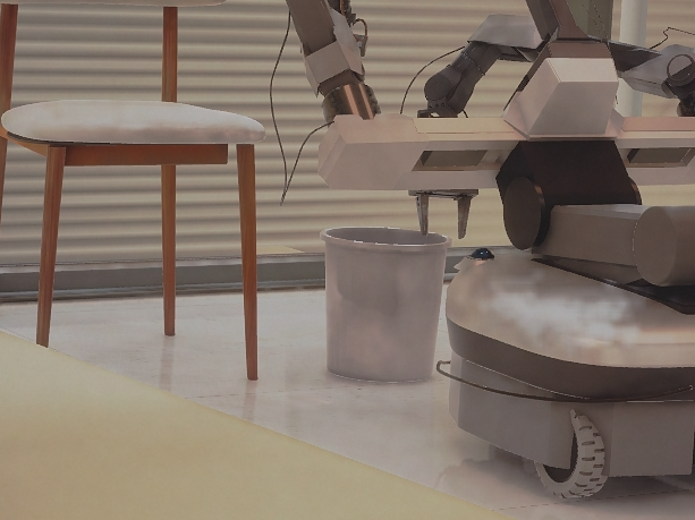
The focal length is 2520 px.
(1) What's the camera depth reading for the grey trash bin at pixel (392, 264)?
A: 7.6 ft B: 13.9 ft
Solution: B
(2) Please determine how far apart the white chair at pixel (91, 136) and the grey trash bin at pixel (392, 264) are.
A: 0.9 ft B: 1.8 ft C: 0.2 ft D: 0.5 ft
Solution: B
(3) Quick one: depth of the white chair at pixel (91, 136)?
A: 27.8 ft B: 3.0 ft C: 6.4 ft D: 13.3 ft
Solution: D
(4) What's the depth of point (565, 114) in this frame?
A: 25.0 ft B: 12.8 ft C: 48.8 ft
Solution: B
(5) Determine whether point (348, 373) is located at a distance greater than 7 ft from the camera.
A: Yes B: No
Solution: A
(6) I want to know how far point (632, 284) is from the camera.
A: 12.0 ft B: 7.5 ft
Solution: A
(7) How far from the camera would you say point (225, 158) is?
A: 6.3 ft B: 9.3 ft C: 13.8 ft
Solution: C
(8) Camera-to-point (276, 341) range?
A: 15.2 ft B: 30.3 ft
Solution: A
